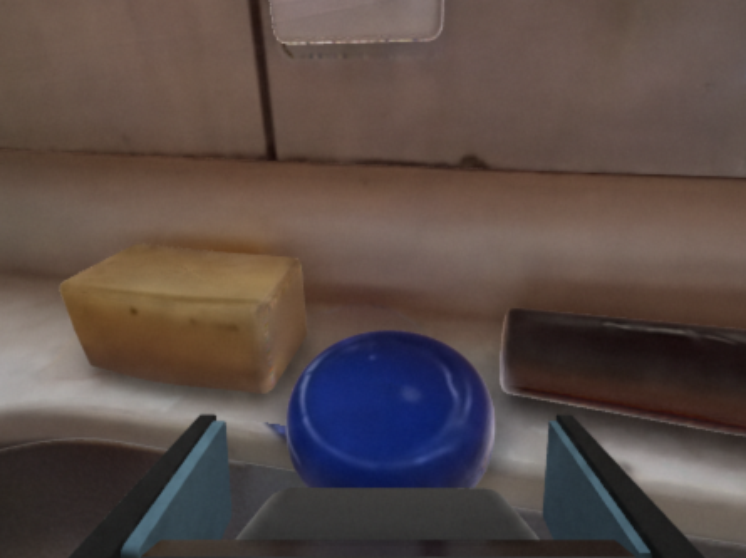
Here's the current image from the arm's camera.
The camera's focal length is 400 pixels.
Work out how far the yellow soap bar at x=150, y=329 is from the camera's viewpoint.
16.5 centimetres.
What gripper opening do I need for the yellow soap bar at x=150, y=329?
6.3 centimetres.
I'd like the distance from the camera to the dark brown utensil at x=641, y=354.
14.6 centimetres.
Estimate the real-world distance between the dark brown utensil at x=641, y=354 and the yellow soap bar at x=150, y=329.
18.9 centimetres.
